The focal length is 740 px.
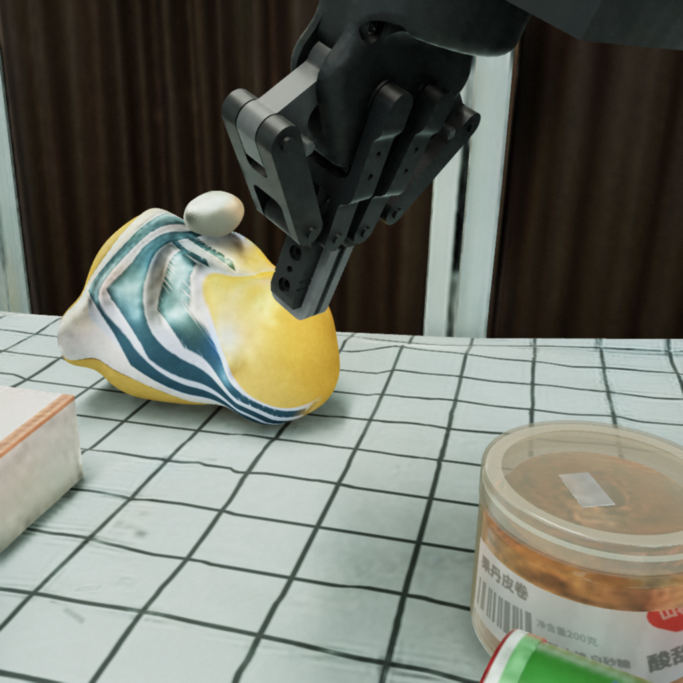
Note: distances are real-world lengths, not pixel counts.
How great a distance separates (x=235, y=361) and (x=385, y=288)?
10.22 inches

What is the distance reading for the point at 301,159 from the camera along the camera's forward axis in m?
0.237

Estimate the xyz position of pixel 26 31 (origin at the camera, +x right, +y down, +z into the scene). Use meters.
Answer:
(-0.303, -0.298, 0.710)

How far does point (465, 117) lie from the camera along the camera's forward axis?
303mm

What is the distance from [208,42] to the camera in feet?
2.101

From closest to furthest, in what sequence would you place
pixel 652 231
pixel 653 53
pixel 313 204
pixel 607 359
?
pixel 313 204, pixel 607 359, pixel 653 53, pixel 652 231

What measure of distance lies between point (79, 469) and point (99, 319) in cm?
8.7

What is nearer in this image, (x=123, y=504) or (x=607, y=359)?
(x=123, y=504)

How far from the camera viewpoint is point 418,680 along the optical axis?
0.251 m

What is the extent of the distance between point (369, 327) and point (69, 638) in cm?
42.4

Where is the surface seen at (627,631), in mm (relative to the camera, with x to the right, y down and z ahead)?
(87, 88, 226)

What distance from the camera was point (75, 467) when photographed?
1.205ft

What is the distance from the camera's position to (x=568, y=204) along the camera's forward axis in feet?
1.944

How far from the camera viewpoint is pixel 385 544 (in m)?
0.327

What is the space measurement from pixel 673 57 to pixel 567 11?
0.466m

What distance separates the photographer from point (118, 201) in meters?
0.726

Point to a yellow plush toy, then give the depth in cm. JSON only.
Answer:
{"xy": [191, 283], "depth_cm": 40.9}

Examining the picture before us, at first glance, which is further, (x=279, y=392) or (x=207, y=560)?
(x=279, y=392)
